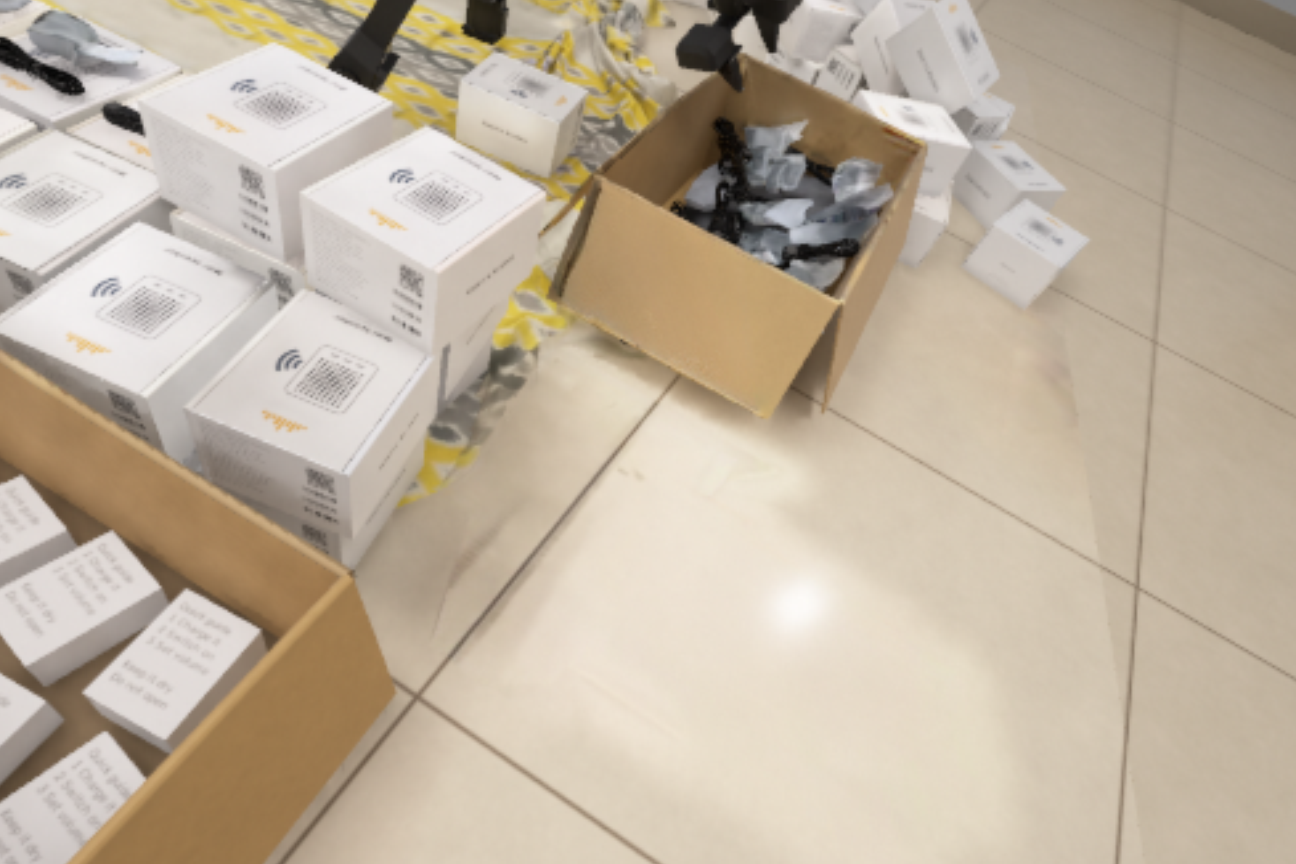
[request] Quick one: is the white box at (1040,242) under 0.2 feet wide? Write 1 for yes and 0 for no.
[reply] 0
